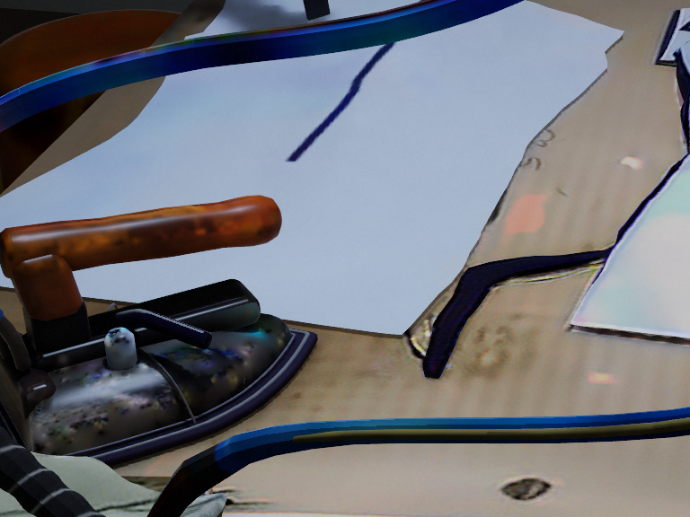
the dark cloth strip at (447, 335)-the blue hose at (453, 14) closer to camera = the blue hose
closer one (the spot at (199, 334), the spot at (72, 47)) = the spot at (199, 334)
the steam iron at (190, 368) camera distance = 1046 mm
